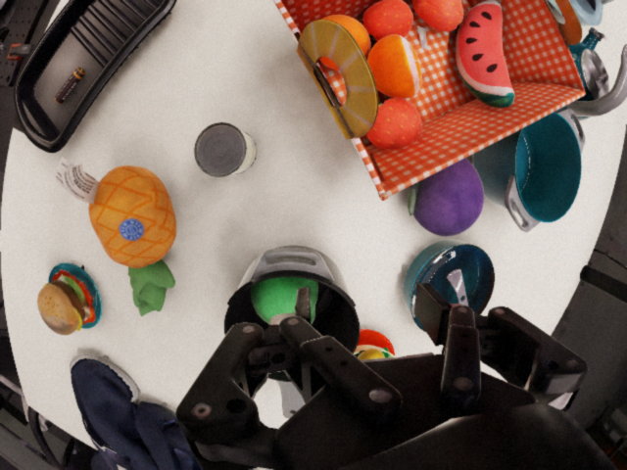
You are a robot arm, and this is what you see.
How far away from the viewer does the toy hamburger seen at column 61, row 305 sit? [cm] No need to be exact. Around 24 centimeters.
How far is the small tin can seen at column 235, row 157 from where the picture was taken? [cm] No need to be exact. That's 22 centimeters.
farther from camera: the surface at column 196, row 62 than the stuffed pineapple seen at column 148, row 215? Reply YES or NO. YES
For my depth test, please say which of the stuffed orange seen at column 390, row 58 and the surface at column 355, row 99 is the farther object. The stuffed orange seen at column 390, row 58 is the more distant one.
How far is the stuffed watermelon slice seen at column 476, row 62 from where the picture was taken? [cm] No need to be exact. The stuffed watermelon slice seen at column 476, row 62 sits about 22 centimeters away.
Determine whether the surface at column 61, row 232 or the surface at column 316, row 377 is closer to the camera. The surface at column 316, row 377, I think.
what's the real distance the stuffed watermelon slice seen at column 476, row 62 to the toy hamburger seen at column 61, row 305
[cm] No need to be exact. Around 51 centimeters, point to point.
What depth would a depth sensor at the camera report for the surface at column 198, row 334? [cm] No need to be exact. Somewhere near 32 centimeters.
